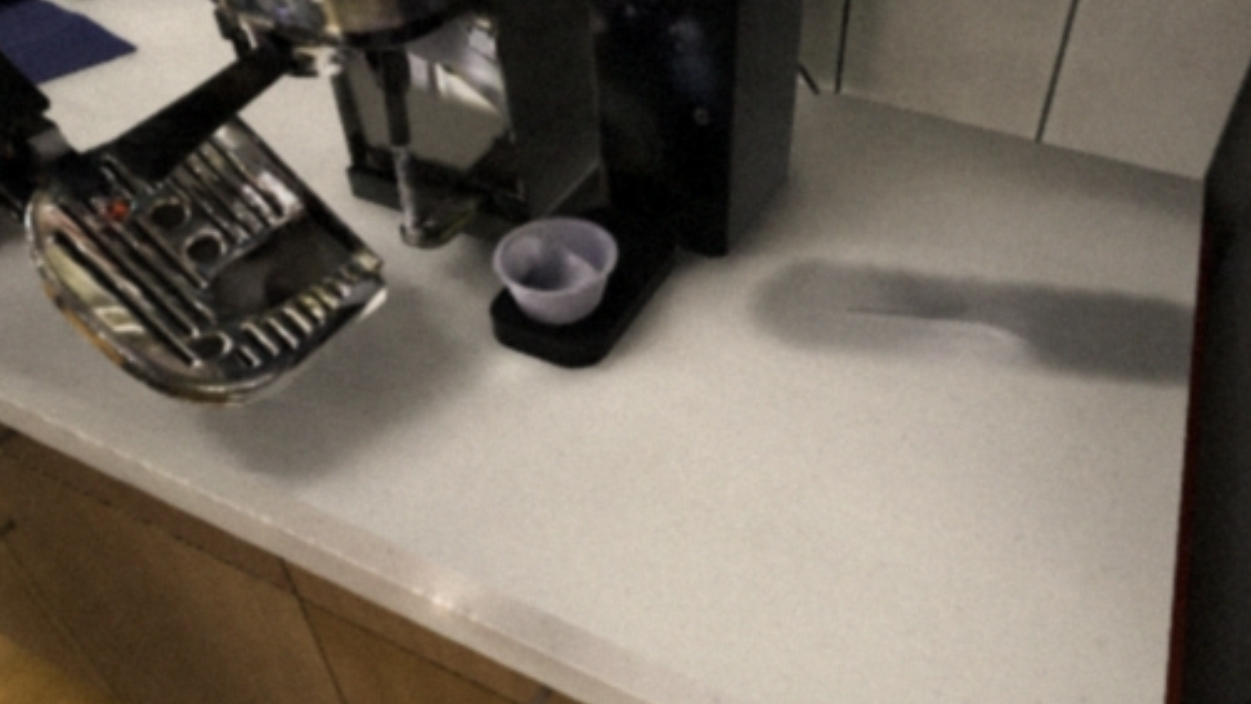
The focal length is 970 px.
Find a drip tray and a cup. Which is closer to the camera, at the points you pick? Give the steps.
Drip tray: at (157, 269), depth ≈ 56.1 cm
Cup: at (580, 257), depth ≈ 71.0 cm
Depths: 56.1 < 71.0
Closer to the camera: drip tray
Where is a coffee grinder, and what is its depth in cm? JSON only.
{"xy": [695, 23], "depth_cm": 65.0}
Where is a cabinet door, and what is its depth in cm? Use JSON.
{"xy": [249, 670], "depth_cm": 90.0}
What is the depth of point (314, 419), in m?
0.63
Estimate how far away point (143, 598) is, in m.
0.91
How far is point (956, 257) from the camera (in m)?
0.78
